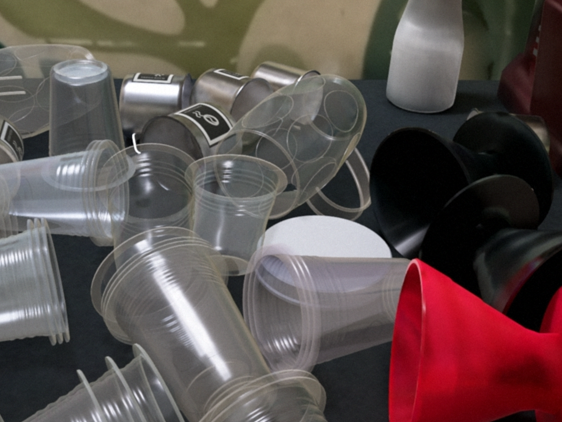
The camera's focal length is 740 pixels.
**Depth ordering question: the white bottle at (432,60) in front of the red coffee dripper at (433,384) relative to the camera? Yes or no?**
No

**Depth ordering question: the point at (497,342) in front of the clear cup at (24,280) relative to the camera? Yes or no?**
Yes

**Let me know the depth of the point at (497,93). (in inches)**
Looks like 28.9 inches.

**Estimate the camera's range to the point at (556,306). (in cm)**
Roughly 35.4 centimeters from the viewpoint.

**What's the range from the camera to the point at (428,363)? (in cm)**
I'd estimate 29.5 centimeters.

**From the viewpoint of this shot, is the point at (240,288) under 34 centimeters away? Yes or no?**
No

